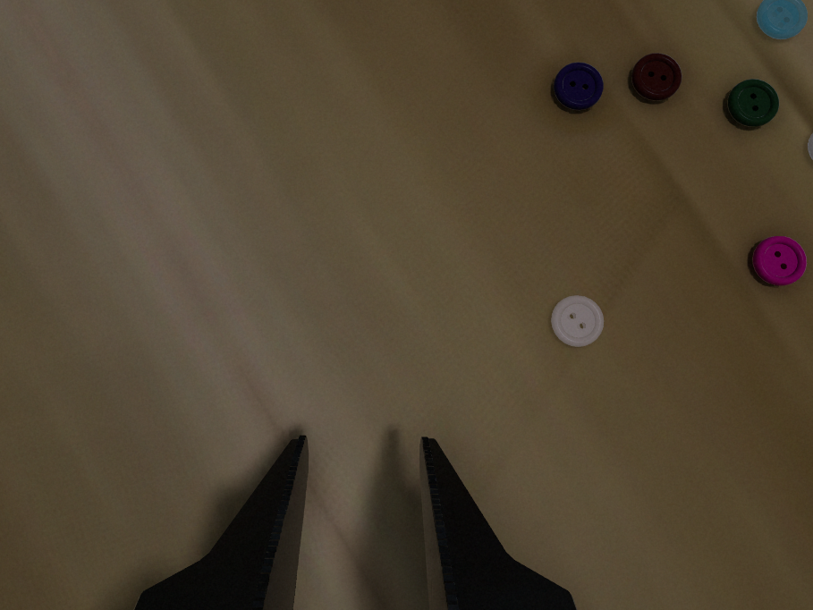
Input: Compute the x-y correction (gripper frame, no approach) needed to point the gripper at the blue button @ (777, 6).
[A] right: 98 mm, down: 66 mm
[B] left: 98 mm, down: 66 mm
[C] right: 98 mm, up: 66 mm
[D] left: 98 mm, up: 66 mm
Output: C
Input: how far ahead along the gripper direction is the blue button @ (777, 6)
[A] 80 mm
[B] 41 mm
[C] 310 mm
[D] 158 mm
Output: A
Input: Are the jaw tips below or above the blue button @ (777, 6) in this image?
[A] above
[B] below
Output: B
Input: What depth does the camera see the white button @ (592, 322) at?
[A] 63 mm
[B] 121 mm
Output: B
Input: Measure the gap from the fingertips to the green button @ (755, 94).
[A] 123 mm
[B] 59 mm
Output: A
